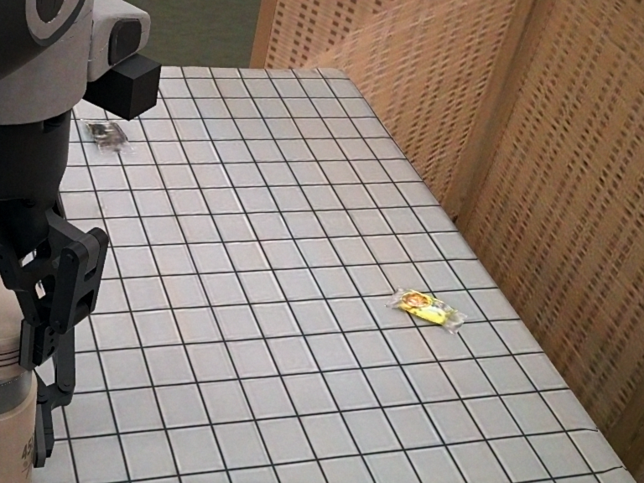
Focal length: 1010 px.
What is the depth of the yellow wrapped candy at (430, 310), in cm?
96.9
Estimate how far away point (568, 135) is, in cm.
135.5
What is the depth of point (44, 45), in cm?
36.9
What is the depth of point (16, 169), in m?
0.488
